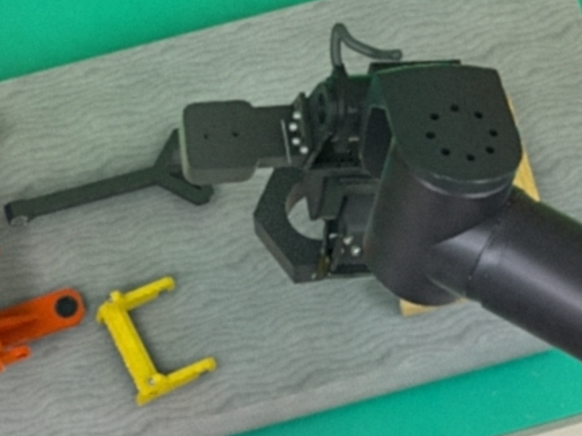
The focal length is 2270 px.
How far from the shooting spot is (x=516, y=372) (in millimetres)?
1807

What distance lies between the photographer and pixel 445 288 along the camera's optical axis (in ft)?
4.547

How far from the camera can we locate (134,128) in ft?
5.892

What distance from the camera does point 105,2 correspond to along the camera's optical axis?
1.919 m

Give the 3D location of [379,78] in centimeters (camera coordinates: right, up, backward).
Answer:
(5.3, 8.4, -136.6)

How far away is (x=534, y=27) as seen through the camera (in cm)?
181.6

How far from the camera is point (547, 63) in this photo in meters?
1.805

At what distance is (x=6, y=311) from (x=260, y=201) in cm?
23.8

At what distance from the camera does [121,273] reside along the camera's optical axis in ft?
5.766

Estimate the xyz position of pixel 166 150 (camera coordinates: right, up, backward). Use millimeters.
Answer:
(-97, 53, -1776)

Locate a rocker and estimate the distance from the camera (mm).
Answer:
[135,355], 1711 mm

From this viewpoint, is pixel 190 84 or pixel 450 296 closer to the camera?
pixel 450 296

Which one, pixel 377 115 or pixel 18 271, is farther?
pixel 18 271

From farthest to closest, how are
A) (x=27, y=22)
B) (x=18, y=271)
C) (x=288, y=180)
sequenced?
(x=27, y=22)
(x=18, y=271)
(x=288, y=180)

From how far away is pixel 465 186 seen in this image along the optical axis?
1.319 metres

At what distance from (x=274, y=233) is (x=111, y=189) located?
18.9 cm

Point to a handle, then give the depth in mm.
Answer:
[204, 197], 1765 mm

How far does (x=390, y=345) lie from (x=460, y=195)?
1.388 ft

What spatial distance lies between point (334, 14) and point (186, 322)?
0.281 meters
